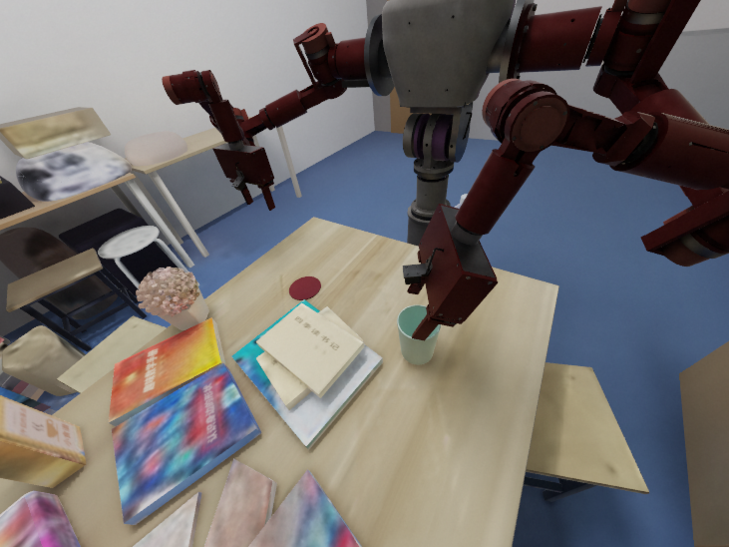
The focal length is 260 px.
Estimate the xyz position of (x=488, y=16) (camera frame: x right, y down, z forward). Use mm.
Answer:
(243, -506, 524)

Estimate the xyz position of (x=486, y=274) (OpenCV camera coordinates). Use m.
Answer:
(0.136, 0.002, 0.299)

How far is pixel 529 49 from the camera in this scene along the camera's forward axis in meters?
0.54

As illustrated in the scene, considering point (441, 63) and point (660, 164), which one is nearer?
point (660, 164)

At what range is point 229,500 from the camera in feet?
1.26

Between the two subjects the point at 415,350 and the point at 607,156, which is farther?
the point at 415,350

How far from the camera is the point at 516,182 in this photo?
27.7 centimetres

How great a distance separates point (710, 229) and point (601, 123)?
26.3cm

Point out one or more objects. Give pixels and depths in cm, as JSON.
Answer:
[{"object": "tan box", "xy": [1, 448], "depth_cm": 36.0}, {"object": "pink flowers", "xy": [175, 291], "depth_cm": 56.2}, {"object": "orange book", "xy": [165, 373], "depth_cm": 54.3}, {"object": "cream notepad", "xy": [312, 343], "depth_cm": 52.4}, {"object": "blue book", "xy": [149, 448], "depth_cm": 44.1}, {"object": "pinkish-brown booklet", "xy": [234, 506], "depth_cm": 37.9}]

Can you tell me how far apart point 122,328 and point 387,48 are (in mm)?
1361

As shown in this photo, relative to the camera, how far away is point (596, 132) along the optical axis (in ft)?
0.94

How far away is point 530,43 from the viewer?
53.6 centimetres

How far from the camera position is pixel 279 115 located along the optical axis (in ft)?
2.92

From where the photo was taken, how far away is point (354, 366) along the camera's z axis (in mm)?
521

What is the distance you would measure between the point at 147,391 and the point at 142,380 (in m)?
0.04

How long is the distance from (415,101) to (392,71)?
0.10 meters

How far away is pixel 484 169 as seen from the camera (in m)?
0.29

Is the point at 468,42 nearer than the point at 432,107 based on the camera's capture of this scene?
Yes
